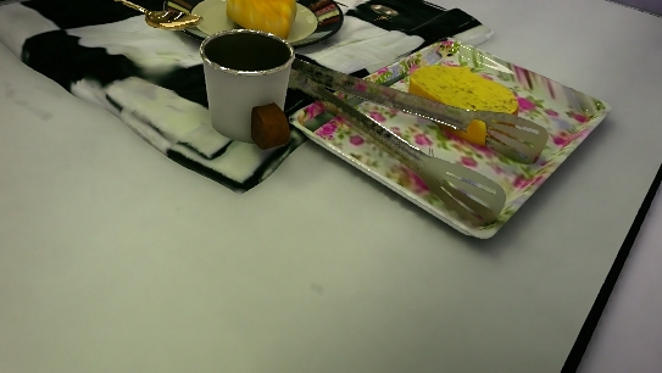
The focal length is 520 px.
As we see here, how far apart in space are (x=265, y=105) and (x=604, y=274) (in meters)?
0.30

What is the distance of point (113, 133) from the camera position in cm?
47.4

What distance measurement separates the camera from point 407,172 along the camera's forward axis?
0.48 metres

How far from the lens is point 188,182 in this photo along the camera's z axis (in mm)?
436

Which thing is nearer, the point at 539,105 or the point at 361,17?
the point at 539,105

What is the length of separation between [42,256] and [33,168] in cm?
10.2

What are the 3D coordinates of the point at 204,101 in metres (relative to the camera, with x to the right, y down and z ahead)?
(-0.123, -0.082, 0.498)

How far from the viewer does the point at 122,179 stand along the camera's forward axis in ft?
1.41

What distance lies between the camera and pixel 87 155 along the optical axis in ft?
1.46

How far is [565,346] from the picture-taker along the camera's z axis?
35.8 centimetres

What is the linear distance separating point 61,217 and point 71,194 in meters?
0.03

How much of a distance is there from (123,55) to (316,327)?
0.37 m

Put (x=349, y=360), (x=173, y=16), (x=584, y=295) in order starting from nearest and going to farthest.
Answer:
(x=349, y=360)
(x=584, y=295)
(x=173, y=16)

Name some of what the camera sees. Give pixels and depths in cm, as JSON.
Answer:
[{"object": "yellow croissant", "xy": [263, 10], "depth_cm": 60.2}, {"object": "metal utensil", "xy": [189, 22], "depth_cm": 45.4}, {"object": "cup", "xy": [249, 89], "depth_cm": 41.7}]

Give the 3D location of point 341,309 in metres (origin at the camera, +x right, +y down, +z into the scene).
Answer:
(0.007, 0.084, 0.358)

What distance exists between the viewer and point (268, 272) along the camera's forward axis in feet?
1.23

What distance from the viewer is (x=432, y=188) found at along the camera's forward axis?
44.5 cm

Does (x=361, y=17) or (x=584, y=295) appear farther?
(x=361, y=17)
